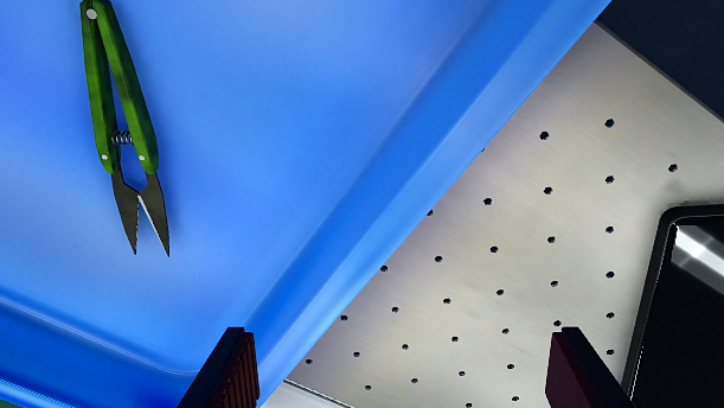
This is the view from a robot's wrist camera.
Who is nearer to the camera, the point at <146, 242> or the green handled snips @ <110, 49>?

green handled snips @ <110, 49>

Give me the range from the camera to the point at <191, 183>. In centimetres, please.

23.9

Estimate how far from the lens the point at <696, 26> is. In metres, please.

0.869

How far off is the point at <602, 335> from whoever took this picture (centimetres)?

27.9

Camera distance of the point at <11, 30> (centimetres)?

20.8

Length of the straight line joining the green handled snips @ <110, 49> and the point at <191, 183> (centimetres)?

6.5

